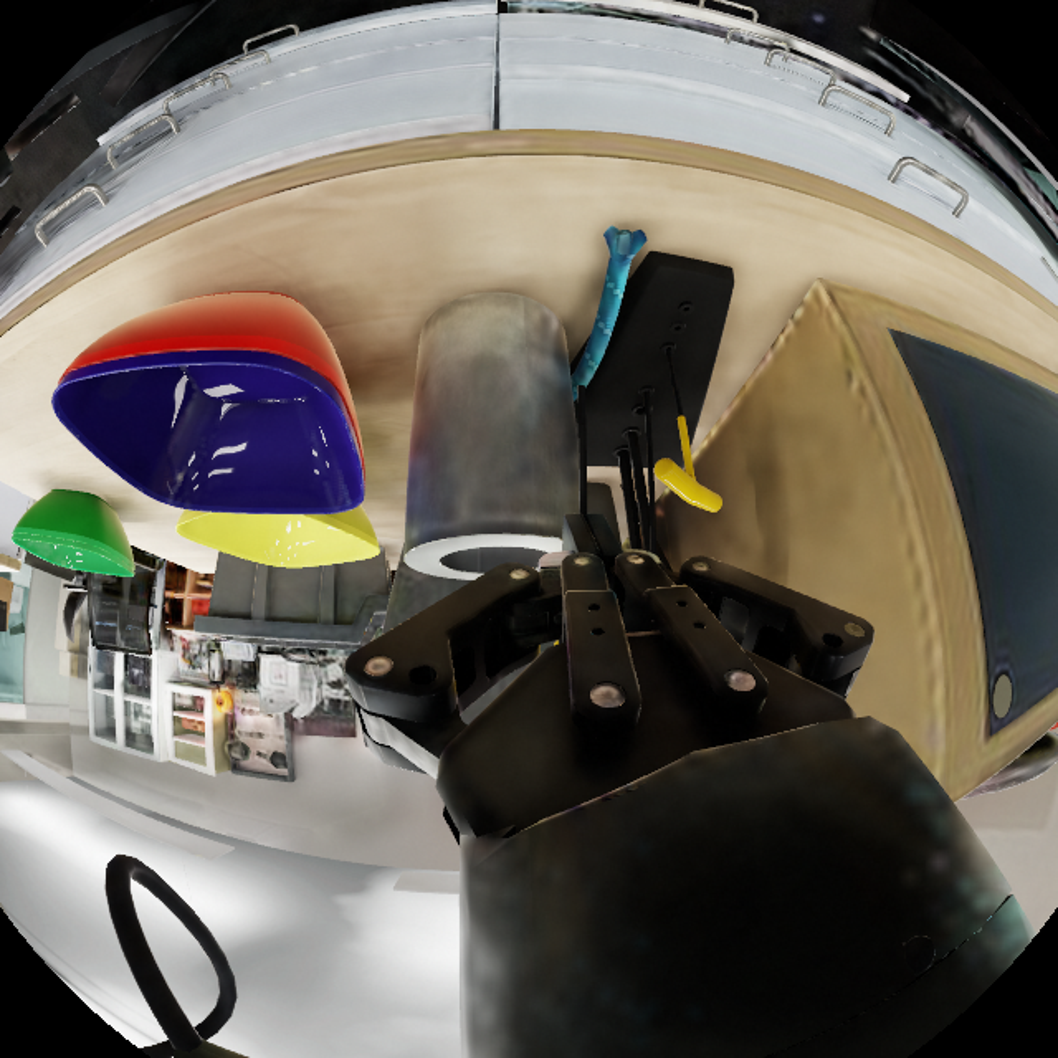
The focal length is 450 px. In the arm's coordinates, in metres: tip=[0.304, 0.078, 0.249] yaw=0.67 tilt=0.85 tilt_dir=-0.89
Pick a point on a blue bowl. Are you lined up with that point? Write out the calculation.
Blue bowl: pixel (138, 420)
Spot straight below the gripper: (551, 258)
Offset right in the image ≈ -0.295 m
Offset up in the image ≈ -0.043 m
Image right, in the arm's axes = (cos(yaw), sin(yaw)) = (cos(0.67), sin(0.67)) = (0.784, 0.621)
Image up, in the arm's axes = (-sin(yaw), cos(yaw)) = (-0.621, 0.784)
Move = offset right × image right + offset up × image up = -0.295 × (0.784, 0.621) + (-0.043) × (-0.621, 0.784) = (-0.205, -0.217) m
New position = tip + move = (0.304, 0.078) + (-0.205, -0.217) = (0.099, -0.139) m
Length of the move = √((-0.205)² + (-0.217)²) = 0.299 m
Lined up (within 0.02 m)? 0.299 ≥ 0.02, so no
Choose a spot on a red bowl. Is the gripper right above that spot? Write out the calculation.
Red bowl: pixel (156, 329)
Spot straight below the gripper: (551, 258)
Offset right in the image ≈ -0.199 m
Offset up in the image ≈ 0.042 m, ignoring height (the point only appears below the landing spot because of the viewpoint)
Image right, in the arm's axes = (cos(yaw), sin(yaw)) = (cos(0.67), sin(0.67)) = (0.784, 0.621)
Image up, in the arm's axes = (-sin(yaw), cos(yaw)) = (-0.621, 0.784)
Move = offset right × image right + offset up × image up = -0.199 × (0.784, 0.621) + 0.042 × (-0.621, 0.784) = (-0.182, -0.091) m
New position = tip + move = (0.304, 0.078) + (-0.182, -0.091) = (0.122, -0.013) m
Length of the move = √((-0.182)² + (-0.091)²) = 0.203 m
Lined up (within 0.02 m)? 0.203 ≥ 0.02, so no
